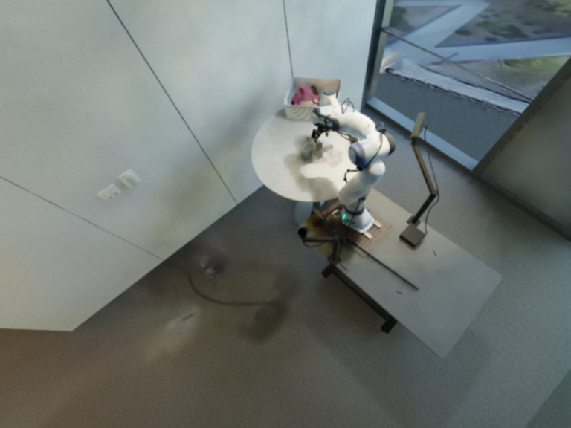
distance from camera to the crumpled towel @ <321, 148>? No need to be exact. 6 ft
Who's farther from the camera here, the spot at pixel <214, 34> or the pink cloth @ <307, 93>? the pink cloth @ <307, 93>
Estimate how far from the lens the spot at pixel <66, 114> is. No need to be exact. 5 ft
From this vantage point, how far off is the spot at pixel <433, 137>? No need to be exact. 10 ft
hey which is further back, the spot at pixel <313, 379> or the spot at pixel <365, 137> the spot at pixel <313, 379>
